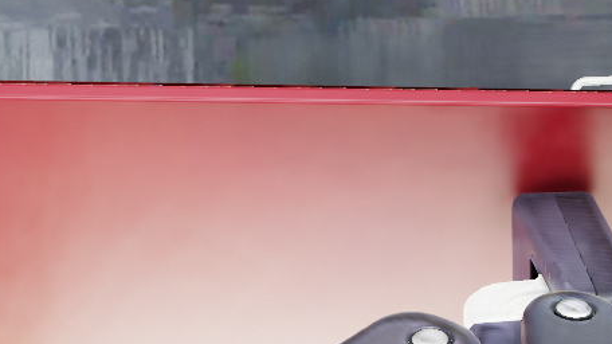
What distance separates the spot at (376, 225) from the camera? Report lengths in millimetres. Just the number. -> 175
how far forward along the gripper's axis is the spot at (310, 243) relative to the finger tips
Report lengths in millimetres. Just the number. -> 13
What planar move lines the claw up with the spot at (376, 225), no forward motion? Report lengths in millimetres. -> left 28, up 1
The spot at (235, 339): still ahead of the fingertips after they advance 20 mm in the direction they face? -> Yes
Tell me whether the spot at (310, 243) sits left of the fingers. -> Yes
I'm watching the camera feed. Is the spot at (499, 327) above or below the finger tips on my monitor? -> Below
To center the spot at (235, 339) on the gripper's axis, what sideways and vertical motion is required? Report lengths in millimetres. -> left 59, down 45
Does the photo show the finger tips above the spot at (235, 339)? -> Yes
